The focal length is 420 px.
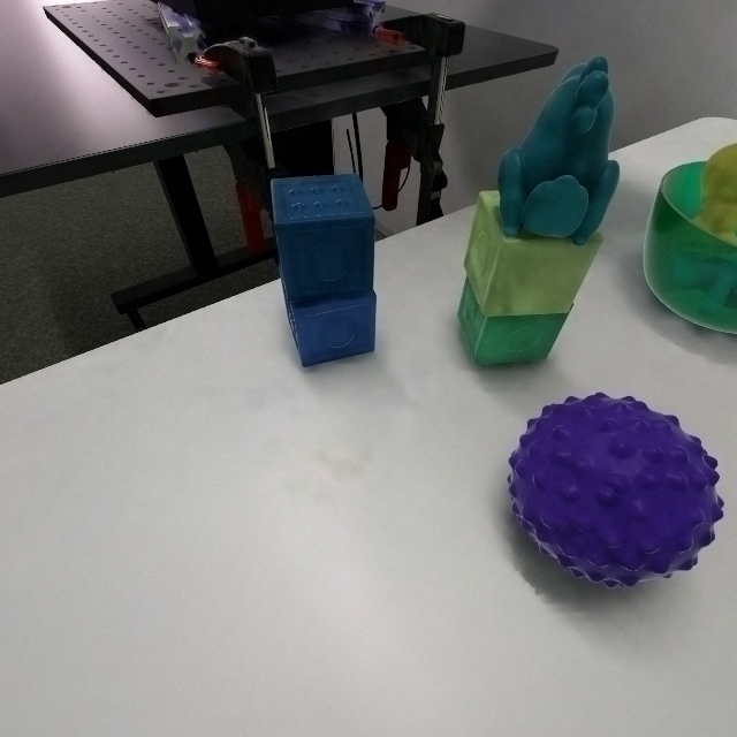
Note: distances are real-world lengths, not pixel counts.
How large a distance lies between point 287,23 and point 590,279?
0.458 metres

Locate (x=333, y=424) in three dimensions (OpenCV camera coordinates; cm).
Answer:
(-2.2, 3.6, 26.6)

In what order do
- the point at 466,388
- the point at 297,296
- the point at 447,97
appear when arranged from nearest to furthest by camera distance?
1. the point at 297,296
2. the point at 466,388
3. the point at 447,97

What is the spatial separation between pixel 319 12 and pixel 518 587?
0.599 meters

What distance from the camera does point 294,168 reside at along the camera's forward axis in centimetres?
45.2

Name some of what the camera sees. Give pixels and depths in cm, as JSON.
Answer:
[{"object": "teal toy", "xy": [542, 197], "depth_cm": 19.4}, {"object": "dark blue block", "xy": [311, 226], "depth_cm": 22.3}, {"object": "purple ball", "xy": [638, 516], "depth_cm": 15.4}]

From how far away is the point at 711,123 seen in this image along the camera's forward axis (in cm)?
62.2

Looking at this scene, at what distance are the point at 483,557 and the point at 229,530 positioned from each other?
0.133m

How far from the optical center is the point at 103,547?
215 mm

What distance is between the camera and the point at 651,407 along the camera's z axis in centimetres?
27.9

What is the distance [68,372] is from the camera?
0.954 ft

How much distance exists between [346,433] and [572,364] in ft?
0.568

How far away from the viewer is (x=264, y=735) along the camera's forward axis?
6.63 inches

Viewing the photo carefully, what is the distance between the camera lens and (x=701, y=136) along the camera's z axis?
58.9cm

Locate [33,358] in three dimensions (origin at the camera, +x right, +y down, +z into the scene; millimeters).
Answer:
(-914, -27, 1139)

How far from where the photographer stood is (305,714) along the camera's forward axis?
0.173 metres

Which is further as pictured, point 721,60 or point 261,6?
point 721,60
